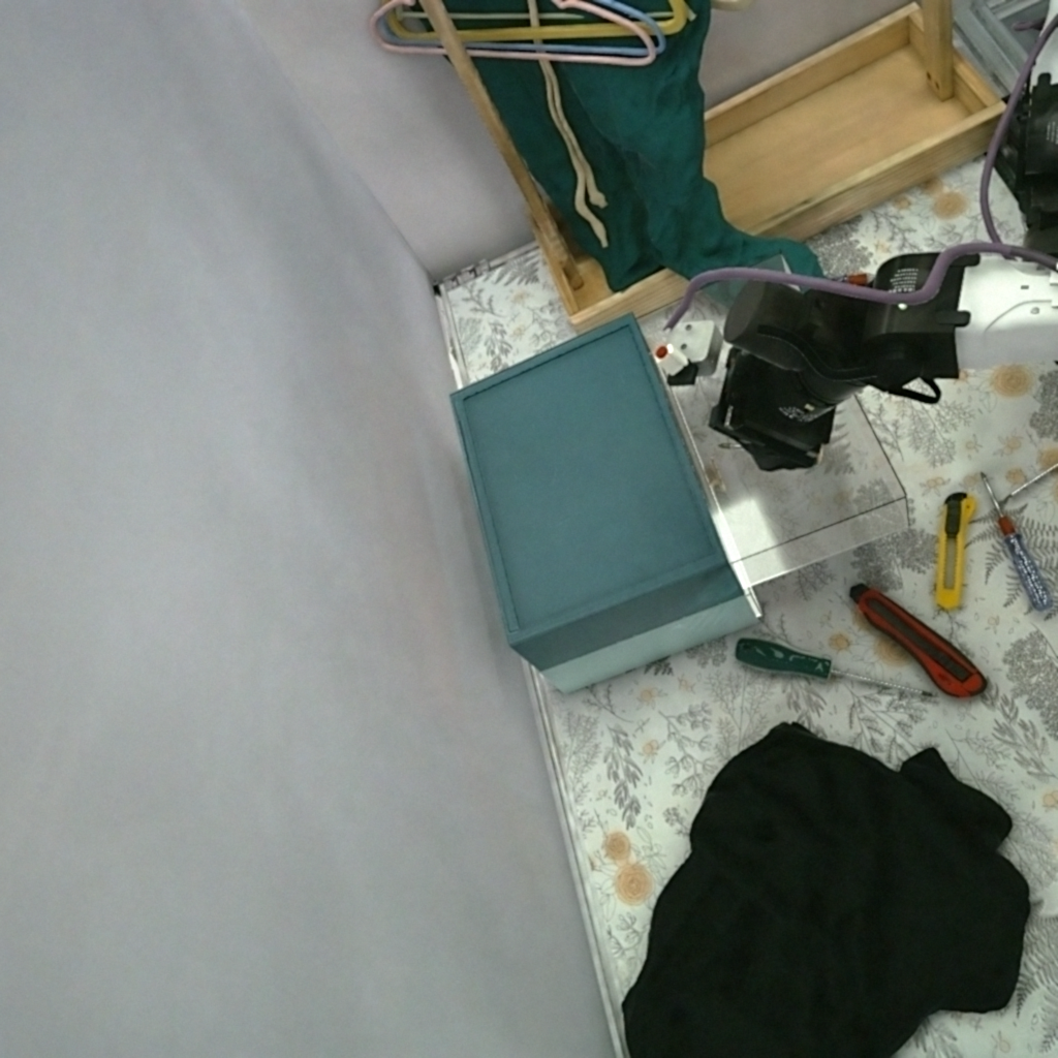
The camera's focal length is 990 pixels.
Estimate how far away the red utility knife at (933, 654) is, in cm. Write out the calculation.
Actual size ≈ 15.8 cm
Endpoints: (857, 583), (976, 695)
Size in pixels = √((976 − 857)² + (695 − 583)²) = 163 px
Distance from the camera = focal length × actual size / size in pixels = 990 × 15.8 / 163 = 96.0 cm
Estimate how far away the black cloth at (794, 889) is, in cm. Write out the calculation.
Actual size ≈ 32.3 cm
Endpoints: (662, 889), (1030, 889)
Size in pixels = 1030 − 662 = 368 px
Distance from the camera = focal length × actual size / size in pixels = 990 × 32.3 / 368 = 86.9 cm
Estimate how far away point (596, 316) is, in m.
1.267
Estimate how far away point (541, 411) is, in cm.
109.5
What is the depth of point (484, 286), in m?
1.435
